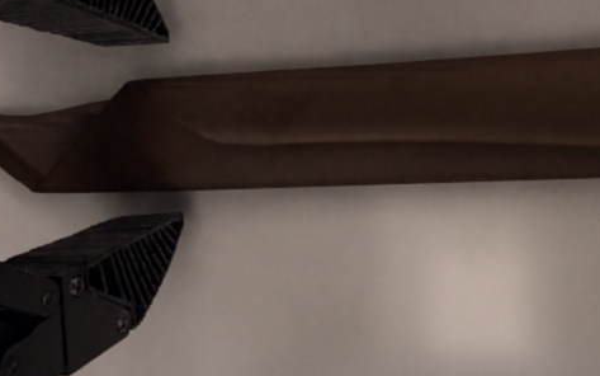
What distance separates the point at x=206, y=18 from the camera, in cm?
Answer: 19.9 centimeters or so.
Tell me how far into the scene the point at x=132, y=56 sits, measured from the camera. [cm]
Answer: Somewhere near 20.7 centimeters.
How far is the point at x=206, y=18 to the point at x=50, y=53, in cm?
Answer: It's about 6.8 centimeters.
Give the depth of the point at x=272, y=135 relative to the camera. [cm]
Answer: 17.9 centimeters from the camera.
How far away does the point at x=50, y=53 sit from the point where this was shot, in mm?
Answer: Its depth is about 213 millimeters.
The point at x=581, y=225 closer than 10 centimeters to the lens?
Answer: no
